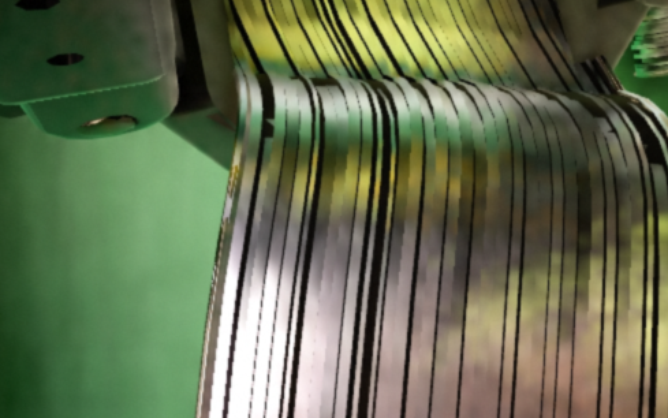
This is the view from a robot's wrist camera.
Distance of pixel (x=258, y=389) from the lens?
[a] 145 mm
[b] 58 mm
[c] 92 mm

c

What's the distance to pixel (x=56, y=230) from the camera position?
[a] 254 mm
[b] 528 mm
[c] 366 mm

a

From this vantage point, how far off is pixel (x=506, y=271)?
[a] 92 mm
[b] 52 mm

a

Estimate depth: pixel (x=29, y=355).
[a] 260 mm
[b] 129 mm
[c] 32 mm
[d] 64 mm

a

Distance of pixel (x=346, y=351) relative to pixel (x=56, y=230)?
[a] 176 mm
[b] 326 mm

a

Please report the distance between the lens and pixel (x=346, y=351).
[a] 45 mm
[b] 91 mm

b

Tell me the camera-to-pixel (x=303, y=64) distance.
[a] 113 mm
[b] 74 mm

a

